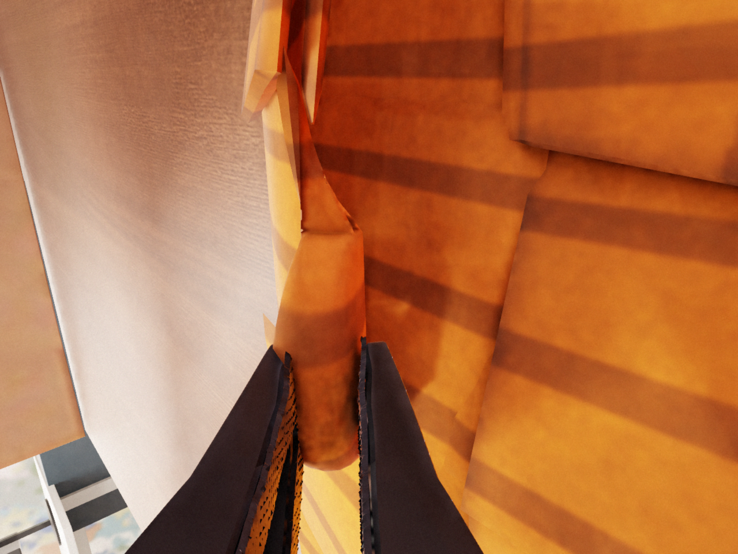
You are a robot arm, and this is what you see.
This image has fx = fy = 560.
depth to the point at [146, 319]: 15.8 inches.
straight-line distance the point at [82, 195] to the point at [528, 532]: 18.2 inches.
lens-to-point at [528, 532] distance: 4.0 inches.
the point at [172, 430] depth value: 16.5 inches.
